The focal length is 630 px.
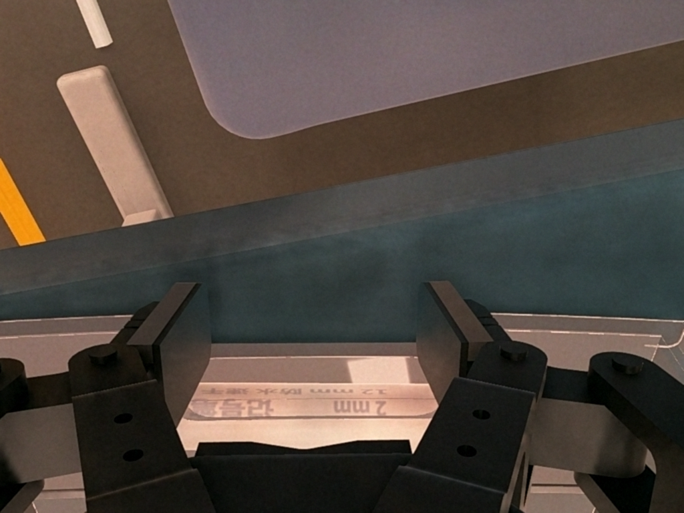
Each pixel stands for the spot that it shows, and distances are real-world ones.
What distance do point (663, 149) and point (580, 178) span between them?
0.91 inches

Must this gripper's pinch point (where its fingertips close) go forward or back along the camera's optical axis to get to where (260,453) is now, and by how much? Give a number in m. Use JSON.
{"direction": "back", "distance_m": 0.068}

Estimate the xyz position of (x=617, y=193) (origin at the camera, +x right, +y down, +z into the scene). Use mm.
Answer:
(69, -16, 156)

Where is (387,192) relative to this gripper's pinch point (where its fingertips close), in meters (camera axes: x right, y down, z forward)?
(0.020, -0.034, 0.014)

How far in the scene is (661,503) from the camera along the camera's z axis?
0.092 meters

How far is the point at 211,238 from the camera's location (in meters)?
0.170

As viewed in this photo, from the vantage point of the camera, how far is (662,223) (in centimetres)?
16.1

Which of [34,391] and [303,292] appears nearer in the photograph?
[34,391]

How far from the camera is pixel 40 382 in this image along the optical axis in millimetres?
114

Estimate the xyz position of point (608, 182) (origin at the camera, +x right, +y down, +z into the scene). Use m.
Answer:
(0.067, -0.019, 0.156)

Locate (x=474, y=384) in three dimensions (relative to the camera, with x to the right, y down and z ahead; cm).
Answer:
(2.0, 1.9, 9.4)

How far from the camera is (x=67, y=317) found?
0.174 m

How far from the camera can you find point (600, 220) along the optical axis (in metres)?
0.160

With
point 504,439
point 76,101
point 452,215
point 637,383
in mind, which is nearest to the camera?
point 504,439

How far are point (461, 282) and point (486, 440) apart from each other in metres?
0.092

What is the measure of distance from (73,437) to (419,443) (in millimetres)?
64

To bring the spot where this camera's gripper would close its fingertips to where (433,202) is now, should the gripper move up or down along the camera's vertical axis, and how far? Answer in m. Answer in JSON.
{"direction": "up", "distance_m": 0.030}

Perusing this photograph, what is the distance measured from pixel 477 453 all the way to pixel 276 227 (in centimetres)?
10.2

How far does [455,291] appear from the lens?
146 mm

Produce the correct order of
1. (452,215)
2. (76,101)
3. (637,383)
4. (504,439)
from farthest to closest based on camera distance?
(76,101)
(452,215)
(637,383)
(504,439)

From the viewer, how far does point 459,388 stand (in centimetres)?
9.3

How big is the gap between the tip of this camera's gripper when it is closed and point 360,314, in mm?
22

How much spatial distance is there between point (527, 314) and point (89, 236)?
0.129m

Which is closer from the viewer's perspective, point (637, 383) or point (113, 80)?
point (637, 383)

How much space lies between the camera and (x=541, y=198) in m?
0.158

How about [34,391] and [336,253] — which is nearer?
[34,391]

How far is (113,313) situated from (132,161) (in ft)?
2.582
